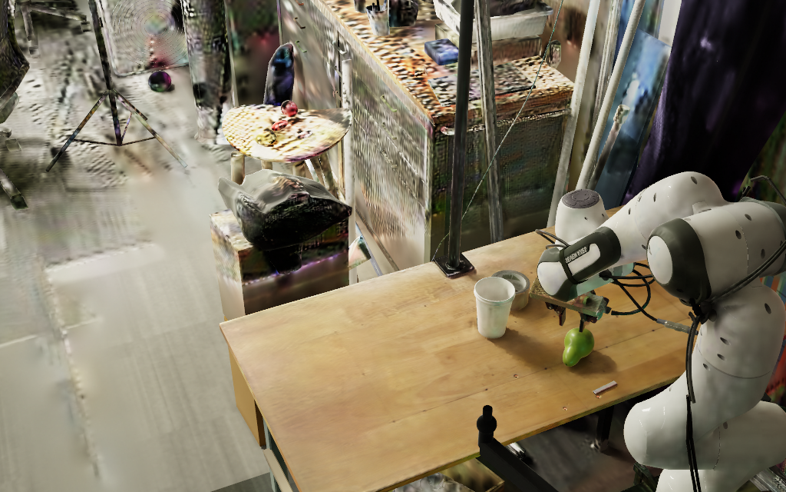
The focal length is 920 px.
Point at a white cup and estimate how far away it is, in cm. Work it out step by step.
Pixel: (498, 307)
Endpoints: (494, 276), (494, 338)
Apparent size = 338 - 276 = 62 px
Actual size: about 13.7 cm
Distance = focal length * actual size / apparent size = 920 * 13.7 / 62 = 203.3 cm
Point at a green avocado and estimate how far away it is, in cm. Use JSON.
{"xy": [578, 343], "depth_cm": 197.2}
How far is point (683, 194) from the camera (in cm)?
132.8
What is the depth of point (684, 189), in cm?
133.0
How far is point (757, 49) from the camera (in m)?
2.27
